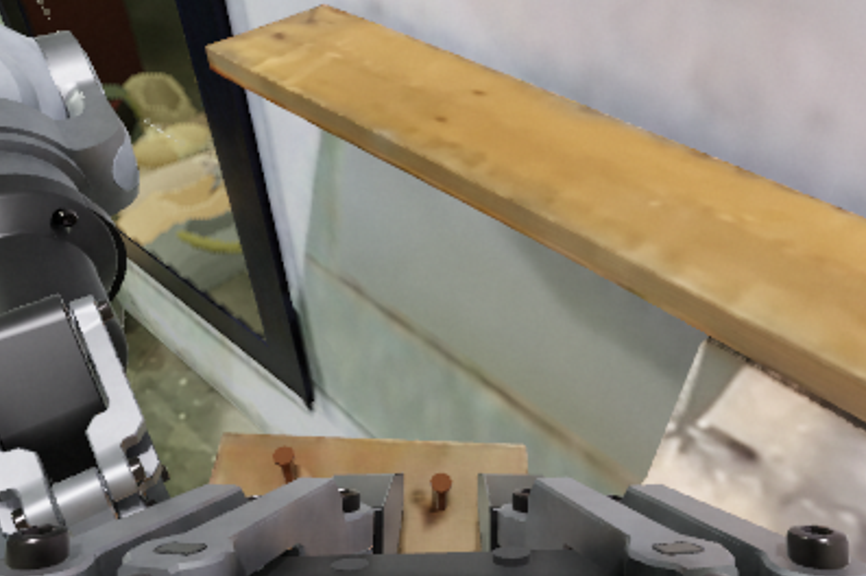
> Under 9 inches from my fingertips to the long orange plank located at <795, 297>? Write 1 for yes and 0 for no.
1
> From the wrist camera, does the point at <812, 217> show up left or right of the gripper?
Right
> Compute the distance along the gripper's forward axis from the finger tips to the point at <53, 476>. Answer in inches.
0.3 inches
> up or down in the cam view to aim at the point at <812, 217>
Up
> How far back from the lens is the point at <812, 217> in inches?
11.5 inches
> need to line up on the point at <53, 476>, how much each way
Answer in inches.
3.9 inches to the left; 0.0 inches up
